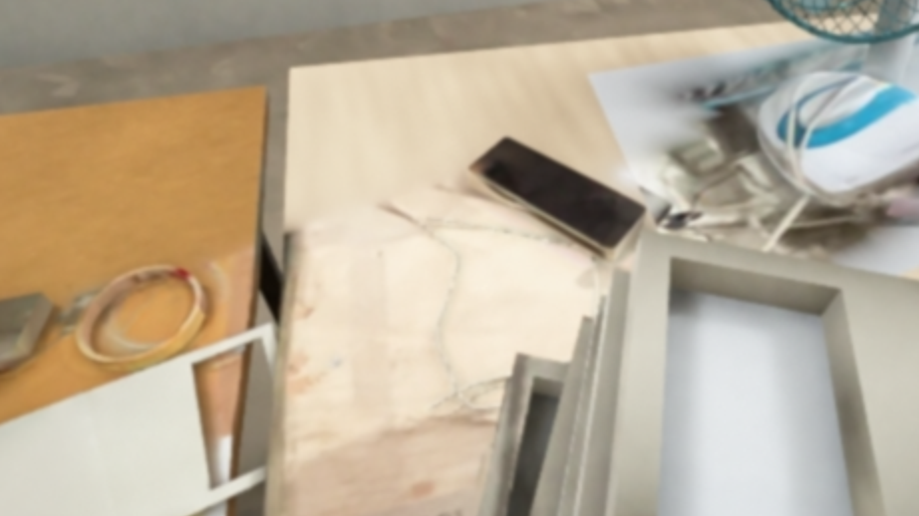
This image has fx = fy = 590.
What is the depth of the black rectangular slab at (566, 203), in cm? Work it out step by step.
Physical size ≈ 16.2 cm
Opposite edges: (477, 159), (632, 236)
Apparent size = √((632 − 477)² + (236 − 159)²) = 173 px
Distance from the camera = focal length × physical size ÷ apparent size = 590 × 16.2 ÷ 173 = 55.2 cm
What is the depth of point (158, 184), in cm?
58.7
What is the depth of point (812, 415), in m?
0.168
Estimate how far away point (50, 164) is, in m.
0.601
